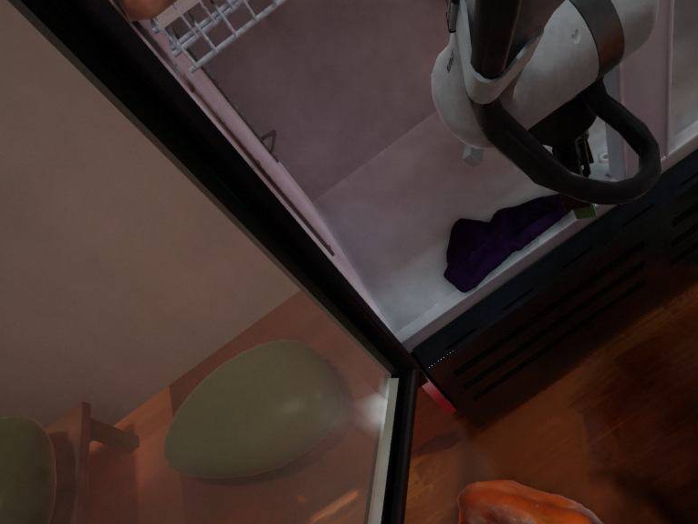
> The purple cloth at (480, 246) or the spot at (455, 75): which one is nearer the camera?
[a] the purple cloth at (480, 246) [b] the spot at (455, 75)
b
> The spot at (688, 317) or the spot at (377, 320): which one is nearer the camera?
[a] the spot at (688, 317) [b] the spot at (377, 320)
b
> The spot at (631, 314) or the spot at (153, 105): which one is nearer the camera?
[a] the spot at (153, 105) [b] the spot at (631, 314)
a
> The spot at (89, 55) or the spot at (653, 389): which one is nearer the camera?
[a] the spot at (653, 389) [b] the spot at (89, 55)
b
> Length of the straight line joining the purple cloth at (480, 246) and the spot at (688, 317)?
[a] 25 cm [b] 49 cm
b
